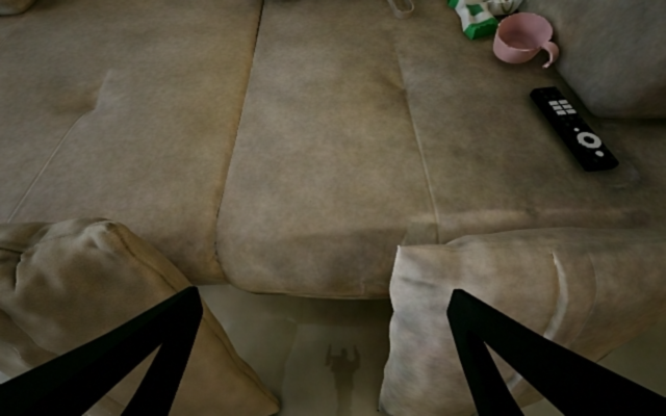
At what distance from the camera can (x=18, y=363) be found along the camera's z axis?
11.14 inches

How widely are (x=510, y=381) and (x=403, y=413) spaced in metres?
0.231

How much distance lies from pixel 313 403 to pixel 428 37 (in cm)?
78.5

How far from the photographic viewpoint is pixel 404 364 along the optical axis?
1.055 ft

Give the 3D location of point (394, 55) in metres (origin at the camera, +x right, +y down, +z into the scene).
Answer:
(0.119, -0.294, 0.510)

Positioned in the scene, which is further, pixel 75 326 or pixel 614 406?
pixel 75 326

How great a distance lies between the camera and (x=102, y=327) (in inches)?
10.02

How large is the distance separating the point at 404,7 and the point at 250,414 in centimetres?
88.4

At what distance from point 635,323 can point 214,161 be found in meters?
0.512

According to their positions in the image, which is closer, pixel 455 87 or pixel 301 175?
pixel 301 175

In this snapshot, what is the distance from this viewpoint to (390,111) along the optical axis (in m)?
0.432

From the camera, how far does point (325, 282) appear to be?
0.350 meters

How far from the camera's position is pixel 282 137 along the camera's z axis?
1.347 feet

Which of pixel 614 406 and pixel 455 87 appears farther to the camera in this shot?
pixel 455 87

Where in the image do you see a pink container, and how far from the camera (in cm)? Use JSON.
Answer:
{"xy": [519, 36], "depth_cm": 48.5}

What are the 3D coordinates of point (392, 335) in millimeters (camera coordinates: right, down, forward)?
(69, 147, 306)

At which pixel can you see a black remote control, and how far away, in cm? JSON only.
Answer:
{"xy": [583, 147], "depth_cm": 36.0}

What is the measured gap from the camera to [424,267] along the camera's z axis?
8.72 inches

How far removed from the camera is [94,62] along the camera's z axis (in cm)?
55.4
